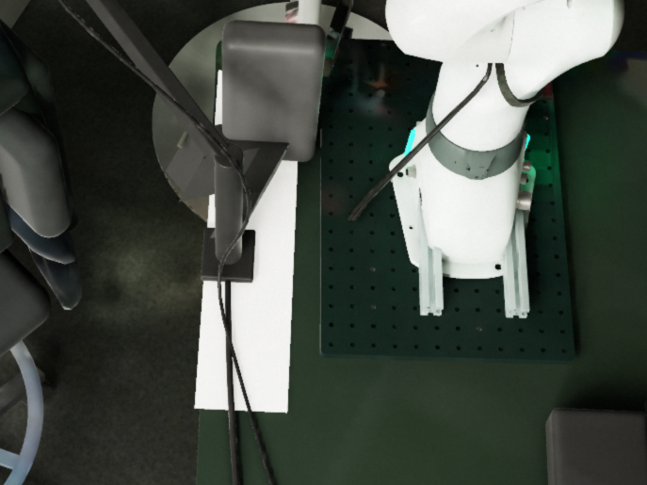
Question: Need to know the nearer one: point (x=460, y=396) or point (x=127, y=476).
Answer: point (x=460, y=396)

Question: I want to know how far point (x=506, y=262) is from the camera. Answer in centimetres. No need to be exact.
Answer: 180

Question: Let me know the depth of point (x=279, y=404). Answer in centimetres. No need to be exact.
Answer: 173

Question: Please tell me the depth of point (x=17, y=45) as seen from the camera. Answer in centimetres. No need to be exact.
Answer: 176

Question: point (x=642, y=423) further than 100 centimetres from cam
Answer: Yes

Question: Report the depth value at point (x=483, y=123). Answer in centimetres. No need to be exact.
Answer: 169

